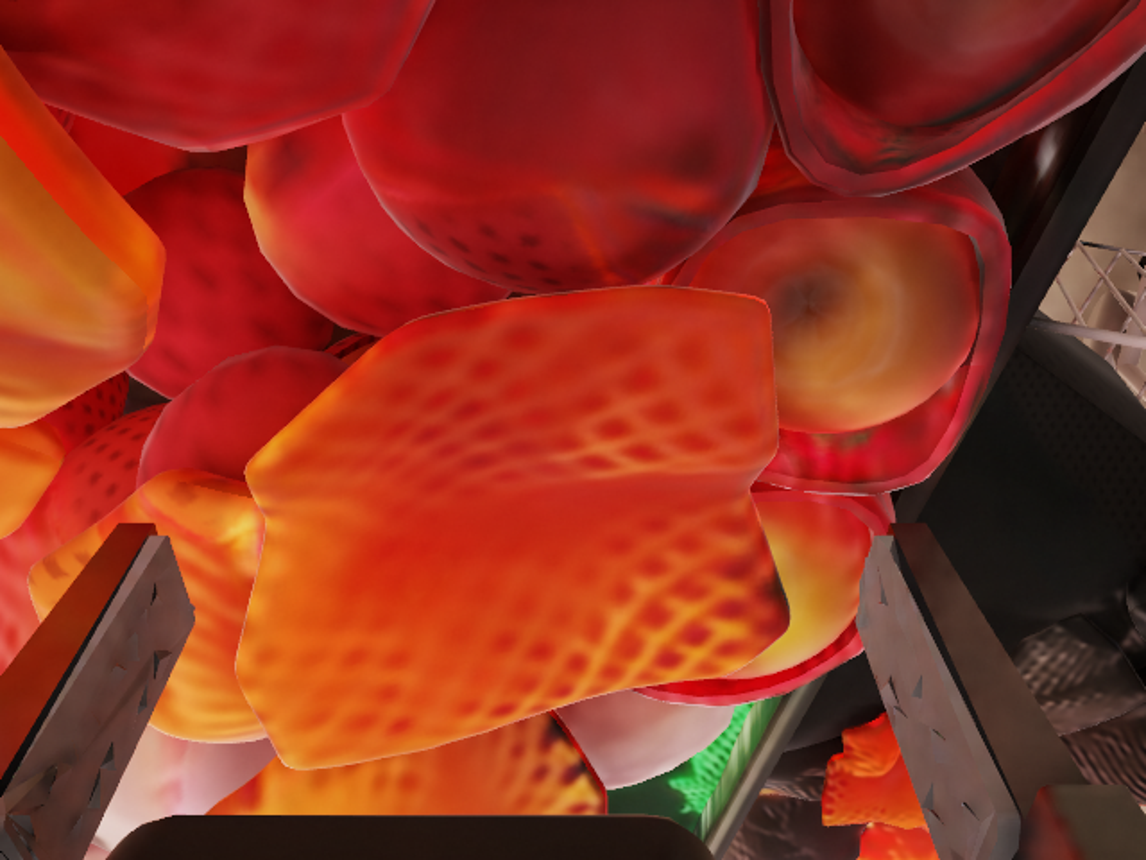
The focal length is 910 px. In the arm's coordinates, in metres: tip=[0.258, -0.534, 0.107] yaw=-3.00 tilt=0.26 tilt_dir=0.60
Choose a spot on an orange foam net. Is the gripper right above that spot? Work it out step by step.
Orange foam net: at (573, 513)
Going straight down, the gripper lands at: (581, 417)
Error right in the picture ≈ -0.004 m
Error up in the picture ≈ -0.033 m
Picture right, in the arm's axes = (cos(yaw), sin(yaw)) = (cos(-3.00), sin(-3.00)) = (-0.990, -0.141)
Picture up, in the arm's axes = (-sin(yaw), cos(yaw)) = (0.141, -0.990)
Move = error right · picture right + error up · picture up = -0.004 · (-0.990, -0.141) + (-0.033) · (0.141, -0.990) = (-0.001, 0.033) m
New position = tip + move = (0.258, -0.534) + (-0.001, 0.033) = (0.257, -0.501) m
Length of the move = √((-0.001)² + 0.033²) = 0.033 m
Lined up (within 0.02 m)? 0.033 ≥ 0.02, so no
